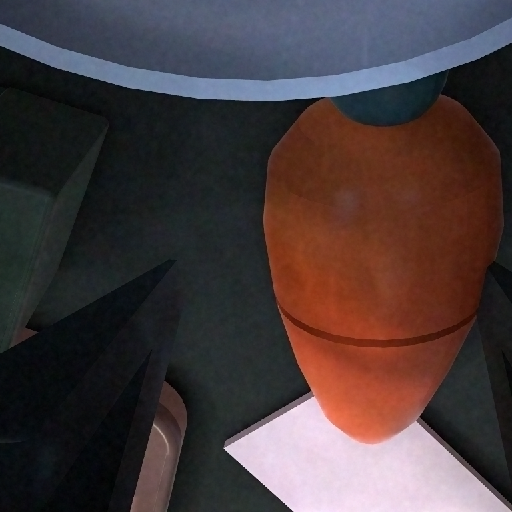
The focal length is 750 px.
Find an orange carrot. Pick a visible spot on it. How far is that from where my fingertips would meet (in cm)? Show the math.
Where the fingertips would meet: pixel (328, 296), depth ≈ 13.5 cm
Orange carrot: pixel (382, 227), depth ≈ 11.5 cm
Ahead = object depth - fingertip depth = 11.5 - 13.5 = -2.0 cm
Right of the fingertips ≈ 0.9 cm
Down from the fingertips ≈ -1.2 cm
Distance = √(ahead² + right² + down²) = √((-2.0)² + 0.9² + (-1.2)²) = 2.5 cm
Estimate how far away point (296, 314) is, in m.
0.133
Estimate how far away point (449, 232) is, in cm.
11.7
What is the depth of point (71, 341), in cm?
10.4
